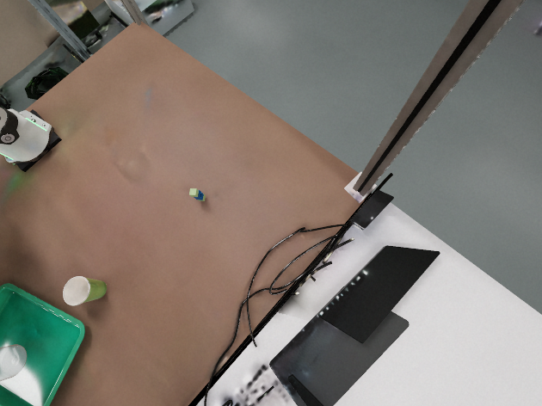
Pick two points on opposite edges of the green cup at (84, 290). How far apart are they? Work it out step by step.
Real size ≈ 7.3 cm
Endpoints: (80, 276), (87, 301)
Apparent size = √((87 - 80)² + (301 - 276)²) = 26 px
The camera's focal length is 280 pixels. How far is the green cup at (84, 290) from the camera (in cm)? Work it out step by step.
Depth = focal length · real size / apparent size = 280 · 7.3 / 26 = 78.6 cm
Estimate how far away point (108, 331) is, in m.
0.775
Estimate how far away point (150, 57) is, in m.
1.107
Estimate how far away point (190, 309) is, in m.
0.768
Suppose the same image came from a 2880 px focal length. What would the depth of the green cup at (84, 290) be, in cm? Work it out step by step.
Depth = focal length · real size / apparent size = 2880 · 7.3 / 26 = 808.6 cm
